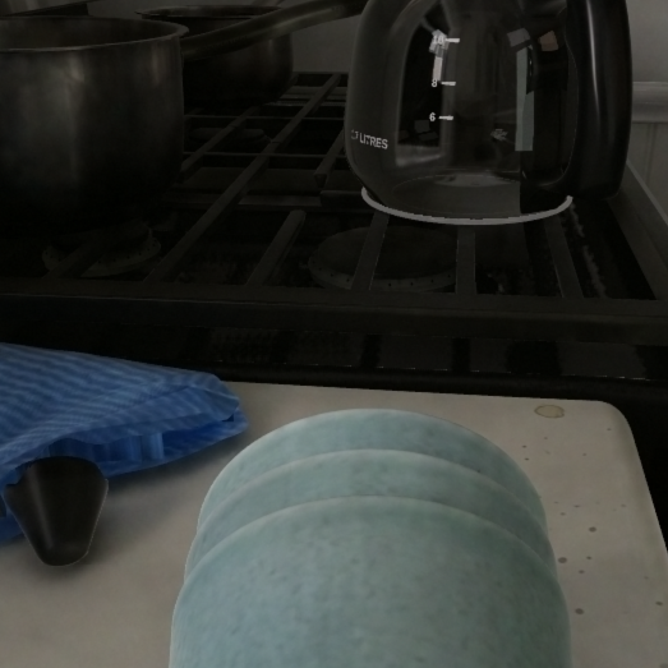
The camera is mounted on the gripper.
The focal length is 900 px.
[request] Which is nearer to the camera, would you say: the glass coffee carafe at (454,114) or the black coffee scoop at (65,512)?
[reply] the black coffee scoop
[request] Which is nearer to the camera, would you say: pixel (136,86) or pixel (44,503)?
[reply] pixel (44,503)
[request] Which is nearer to the camera, would you say: pixel (479,388) or pixel (101,644)?
[reply] pixel (101,644)
[request] Which is nearer to the camera, would you say: pixel (32,148) or pixel (227,12)?
[reply] pixel (32,148)
